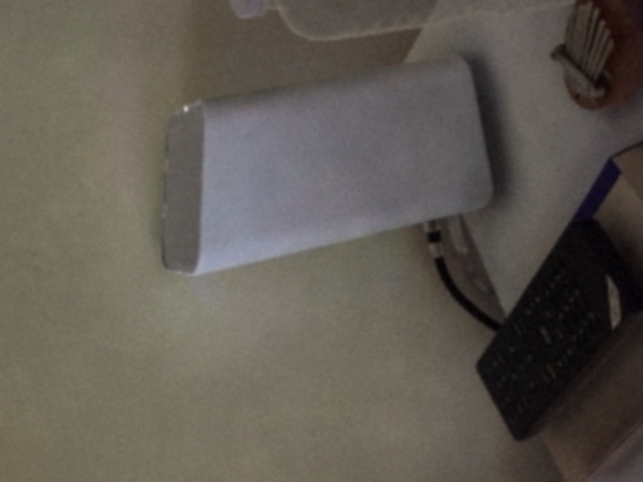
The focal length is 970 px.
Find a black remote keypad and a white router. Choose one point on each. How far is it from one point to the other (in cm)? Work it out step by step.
Black remote keypad: pixel (534, 358), depth ≈ 54.8 cm
White router: pixel (391, 123), depth ≈ 60.5 cm
Gap in the image plane ≈ 15.7 cm
Depth gap = 60.5 - 54.8 = 5.7 cm
Straight-line distance = √(gap in the image plane² + depth gap²) = √(15.7² + 5.7²) = 16.7 cm
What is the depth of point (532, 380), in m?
0.55
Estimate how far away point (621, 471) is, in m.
0.58
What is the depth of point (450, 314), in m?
0.72
